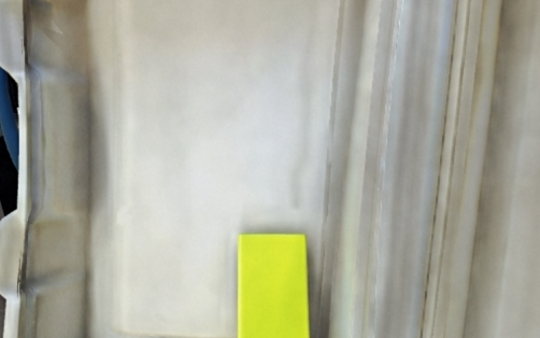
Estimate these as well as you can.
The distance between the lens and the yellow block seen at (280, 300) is 18.2cm.
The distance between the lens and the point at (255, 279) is 18.4cm.
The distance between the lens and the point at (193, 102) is 19.3cm.
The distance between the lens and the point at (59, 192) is 17.7cm.
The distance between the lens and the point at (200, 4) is 19.1cm.
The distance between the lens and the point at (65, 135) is 17.9cm.
